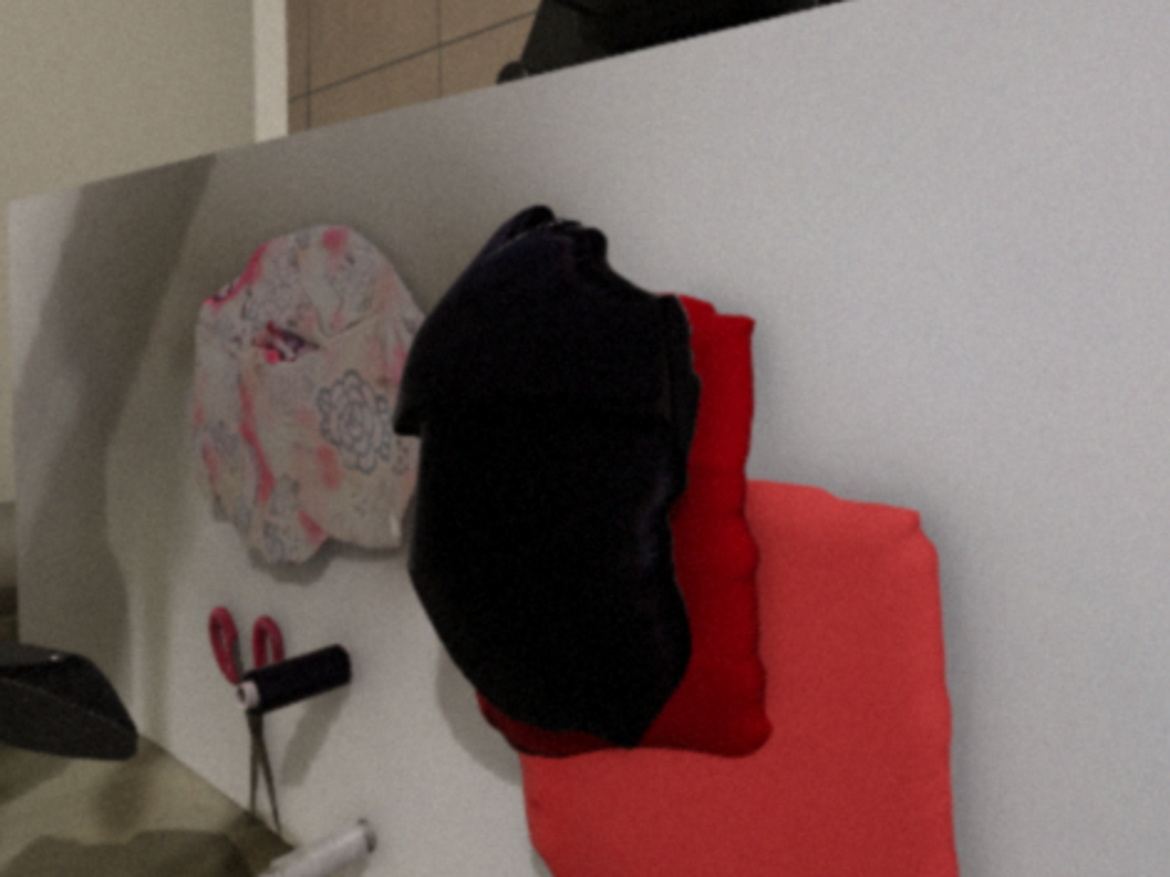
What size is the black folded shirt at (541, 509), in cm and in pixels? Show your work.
True size ≈ 18.8 cm
Opposite edges: (534, 725), (553, 213)
Size in the image = √((553 − 534)² + (725 − 213)²) = 512 px
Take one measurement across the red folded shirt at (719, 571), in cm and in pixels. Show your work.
True size ≈ 14.5 cm
Opposite edges: (703, 752), (744, 314)
Size in the image = √((744 − 703)² + (752 − 314)²) = 440 px
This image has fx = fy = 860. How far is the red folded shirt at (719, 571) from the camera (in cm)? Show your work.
Depth = focal length × true size ÷ size in the image = 860 × 14.5 ÷ 440 = 28.3 cm
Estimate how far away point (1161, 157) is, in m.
0.222
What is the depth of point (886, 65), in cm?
27.0
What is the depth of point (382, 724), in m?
0.457
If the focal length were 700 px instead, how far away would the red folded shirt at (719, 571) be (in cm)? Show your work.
Depth = focal length × true size ÷ size in the image = 700 × 14.5 ÷ 440 = 23.1 cm
